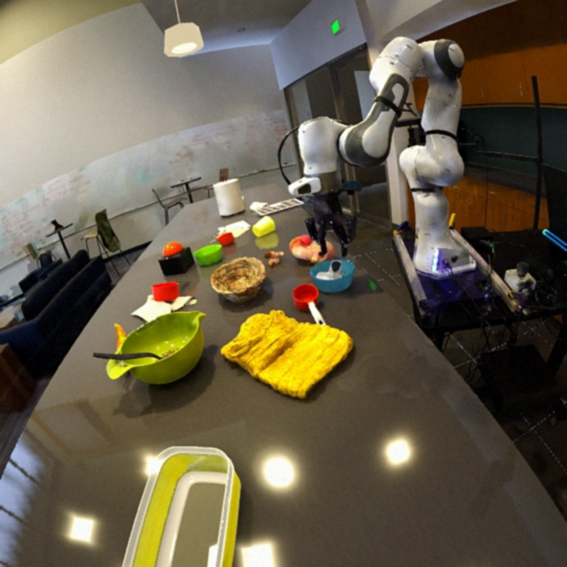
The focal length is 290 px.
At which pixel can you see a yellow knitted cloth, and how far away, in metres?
[305,354], 0.523 metres

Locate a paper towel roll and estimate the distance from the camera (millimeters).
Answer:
(226,202), 1773 millimeters

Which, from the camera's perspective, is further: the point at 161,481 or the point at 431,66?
the point at 431,66

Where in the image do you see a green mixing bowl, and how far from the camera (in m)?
[170, 337], 0.649 m

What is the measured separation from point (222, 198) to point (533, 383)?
2.057 meters

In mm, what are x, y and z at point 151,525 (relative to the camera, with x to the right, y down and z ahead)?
(-167, 305, 247)

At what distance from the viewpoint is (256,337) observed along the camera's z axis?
1.798ft

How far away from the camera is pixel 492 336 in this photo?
5.206ft

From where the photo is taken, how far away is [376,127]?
524 millimetres

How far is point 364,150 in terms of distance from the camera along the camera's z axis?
53.6cm

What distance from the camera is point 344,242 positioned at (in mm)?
711

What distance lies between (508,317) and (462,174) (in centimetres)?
40.8

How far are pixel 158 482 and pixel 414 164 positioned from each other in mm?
930

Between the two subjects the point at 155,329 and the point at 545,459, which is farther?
the point at 545,459

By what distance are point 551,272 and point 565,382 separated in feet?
3.570

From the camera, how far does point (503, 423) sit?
1047 mm

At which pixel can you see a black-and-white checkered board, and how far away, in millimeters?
(265,209), 1706 millimeters

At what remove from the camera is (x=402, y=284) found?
7.864 ft

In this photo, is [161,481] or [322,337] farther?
[322,337]

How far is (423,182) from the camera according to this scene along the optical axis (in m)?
0.769

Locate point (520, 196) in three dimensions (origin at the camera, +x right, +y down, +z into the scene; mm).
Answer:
(1706, -628, 1527)
